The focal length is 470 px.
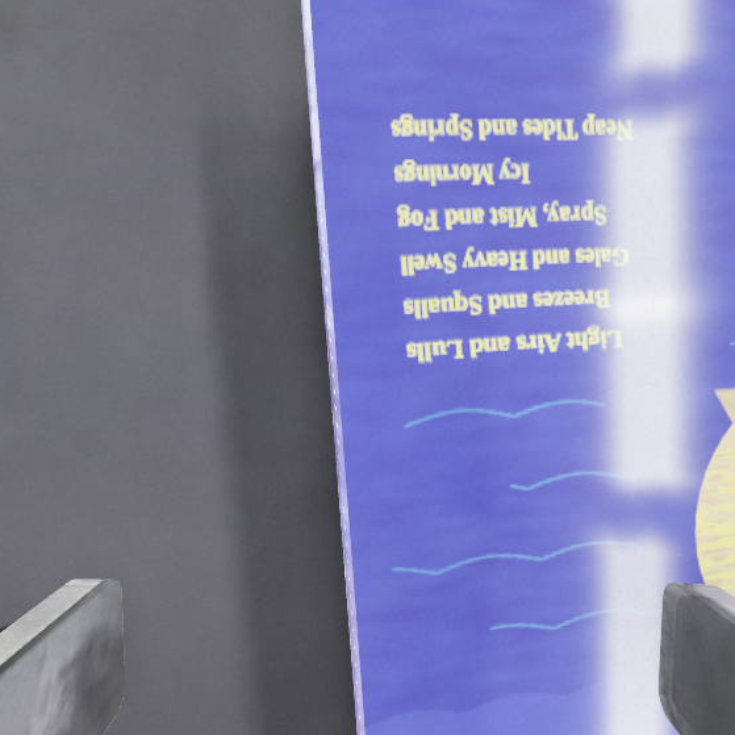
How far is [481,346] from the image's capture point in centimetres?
9.8

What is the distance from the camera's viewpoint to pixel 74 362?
0.410 feet

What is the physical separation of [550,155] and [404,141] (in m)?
0.031

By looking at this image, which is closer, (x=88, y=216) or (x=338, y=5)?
(x=338, y=5)

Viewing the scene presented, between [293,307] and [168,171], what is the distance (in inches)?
1.89

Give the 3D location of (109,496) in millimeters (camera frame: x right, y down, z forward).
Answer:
(-70, 35, 127)

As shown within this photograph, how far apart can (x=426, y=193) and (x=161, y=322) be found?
7.8 centimetres

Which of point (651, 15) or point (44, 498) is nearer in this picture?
point (651, 15)

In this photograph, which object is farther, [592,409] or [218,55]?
[218,55]

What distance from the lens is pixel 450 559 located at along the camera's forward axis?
99mm

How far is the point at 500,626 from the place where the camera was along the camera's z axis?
10.1cm

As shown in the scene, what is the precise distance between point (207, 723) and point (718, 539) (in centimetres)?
14.3

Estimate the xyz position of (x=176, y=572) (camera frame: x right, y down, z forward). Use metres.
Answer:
(-0.053, 0.057, 0.130)

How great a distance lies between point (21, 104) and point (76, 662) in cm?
13.1

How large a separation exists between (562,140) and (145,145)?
0.104 m

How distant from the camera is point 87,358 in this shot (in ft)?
0.411

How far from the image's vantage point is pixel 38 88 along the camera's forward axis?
122 millimetres

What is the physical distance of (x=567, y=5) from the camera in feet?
0.323

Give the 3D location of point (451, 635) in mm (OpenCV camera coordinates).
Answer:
(18, 58, 100)

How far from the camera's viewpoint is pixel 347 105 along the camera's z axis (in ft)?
0.308

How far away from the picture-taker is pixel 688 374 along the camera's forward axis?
0.342 ft
